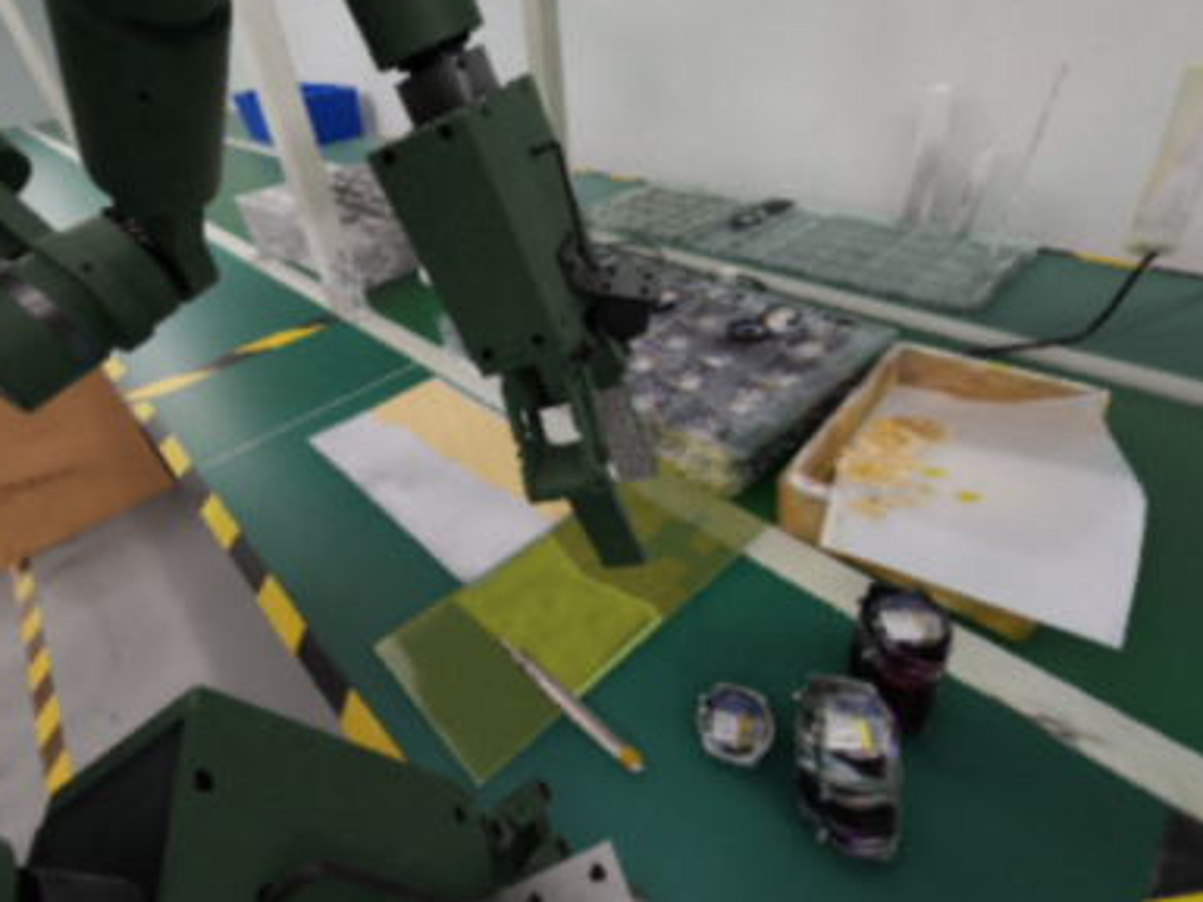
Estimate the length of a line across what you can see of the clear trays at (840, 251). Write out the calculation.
Actual span: about 45.7 cm
Edges: (699, 228), (1008, 280)
Apparent span = sqrt((1008 - 699)^2 + (280 - 228)^2) = 313 px
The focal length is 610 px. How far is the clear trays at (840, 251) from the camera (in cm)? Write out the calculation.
Depth = focal length * actual span / apparent span = 610 * 45.7 / 313 = 89.1 cm
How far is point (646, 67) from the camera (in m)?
1.25
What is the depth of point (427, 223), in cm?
21.7
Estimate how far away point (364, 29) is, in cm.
21.0
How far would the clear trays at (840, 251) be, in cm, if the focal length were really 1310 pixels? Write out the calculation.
Depth = focal length * actual span / apparent span = 1310 * 45.7 / 313 = 191.3 cm
